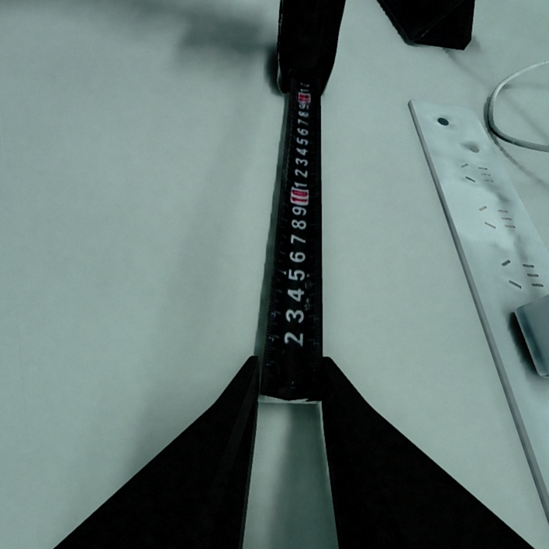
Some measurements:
[request] How much depth separates pixel 464,314 from the black tape measure located at 312,22? Tell me briefly.
[reply] That's about 3.5 cm.
[request] Now find how far the black tape measure located at 312,22 is from the white charging cable located at 530,145. Tell me briefly.
[reply] About 18.1 cm.
[request] What's the depth to pixel 305,343? Tell me briefly.
[reply] I'd say 11.0 cm.
[request] need distance pixel 305,343 to pixel 136,144
Tell me briefly.
[reply] Just about 16.7 cm.
[request] In this picture, how far from the camera is the white charging cable located at 530,145? Tell me briefly.
[reply] Roughly 20.3 cm.
[request] Estimate how far from the lens pixel 50,106 is. Tell me briefly.
[reply] Looks like 19.1 cm.
[request] Pixel 470,371 — depth? Tell me briefly.
[reply] Roughly 13.3 cm.
